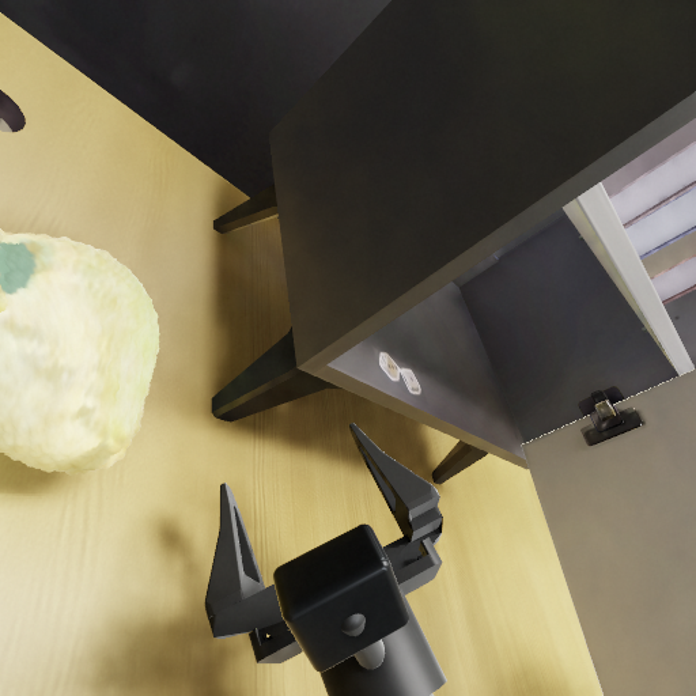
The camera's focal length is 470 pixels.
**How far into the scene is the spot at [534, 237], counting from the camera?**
69.0 cm

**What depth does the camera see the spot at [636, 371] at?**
53.5 cm

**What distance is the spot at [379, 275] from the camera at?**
30.3 cm

